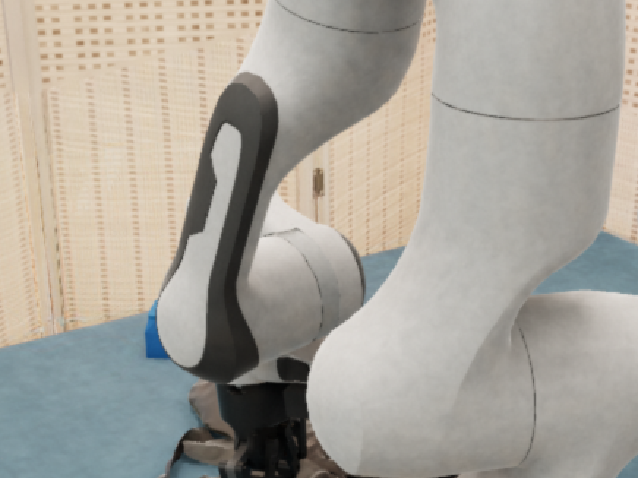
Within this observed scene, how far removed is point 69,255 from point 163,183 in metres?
0.180

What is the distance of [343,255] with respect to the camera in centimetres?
96.2

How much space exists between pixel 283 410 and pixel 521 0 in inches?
21.29

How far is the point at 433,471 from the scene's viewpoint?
72.5 cm

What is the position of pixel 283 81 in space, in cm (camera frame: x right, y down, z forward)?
(-2.5, -10.8, 81.6)

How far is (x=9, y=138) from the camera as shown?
5.496 feet

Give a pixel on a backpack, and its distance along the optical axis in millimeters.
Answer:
(209, 410), 1348 millimeters

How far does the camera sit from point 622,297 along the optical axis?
77.0 cm

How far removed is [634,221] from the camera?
76.00 inches

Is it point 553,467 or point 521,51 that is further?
point 553,467

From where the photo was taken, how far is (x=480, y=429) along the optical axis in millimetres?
710

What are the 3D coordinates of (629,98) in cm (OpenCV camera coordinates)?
(49.8, -22.4, 190.1)

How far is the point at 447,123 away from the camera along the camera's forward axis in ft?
2.208

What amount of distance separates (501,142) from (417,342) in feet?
0.427

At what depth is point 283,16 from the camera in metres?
0.812

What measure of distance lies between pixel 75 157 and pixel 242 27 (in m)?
0.309
